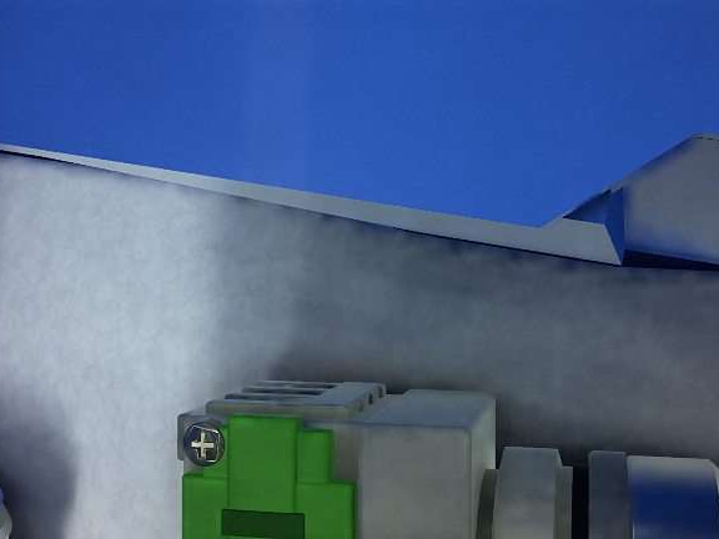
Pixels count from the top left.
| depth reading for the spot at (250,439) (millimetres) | 110 |
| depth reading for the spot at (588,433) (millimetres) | 129 |
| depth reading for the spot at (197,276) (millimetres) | 145 |
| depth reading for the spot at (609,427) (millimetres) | 129 |
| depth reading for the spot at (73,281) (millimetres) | 150 |
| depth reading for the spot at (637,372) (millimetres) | 128 |
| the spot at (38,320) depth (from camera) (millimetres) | 152 |
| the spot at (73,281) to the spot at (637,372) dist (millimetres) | 85 |
